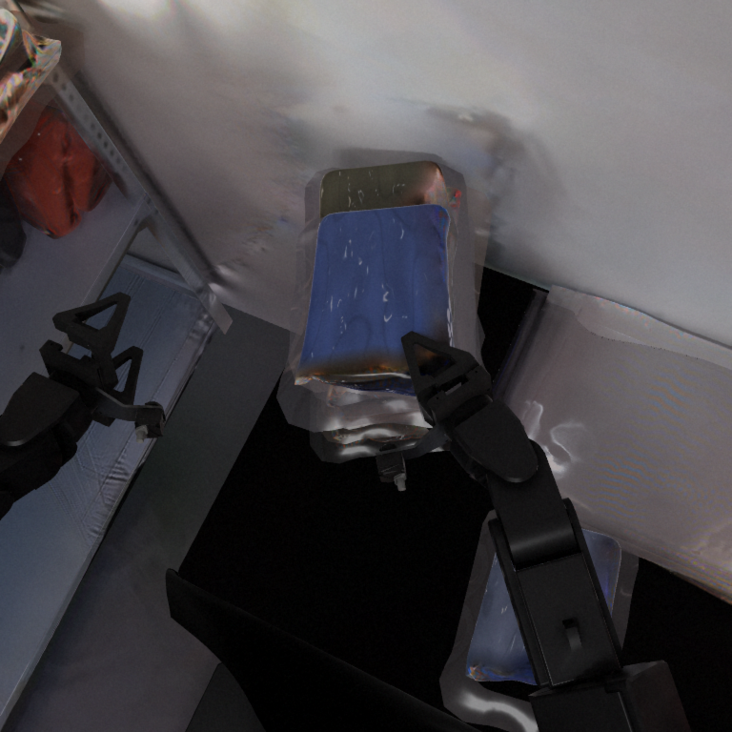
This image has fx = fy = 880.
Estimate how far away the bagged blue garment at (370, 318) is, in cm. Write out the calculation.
Physical size ≈ 20.3 cm
Opposite edges: (289, 320), (475, 316)
Size in the image = √((475 - 289)² + (320 - 316)²) = 186 px
Depth = focal length · physical size / size in the image = 880 · 20.3 / 186 = 96.0 cm
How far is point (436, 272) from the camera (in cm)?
92.6
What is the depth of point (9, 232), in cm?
146.5
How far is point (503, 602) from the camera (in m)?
1.10
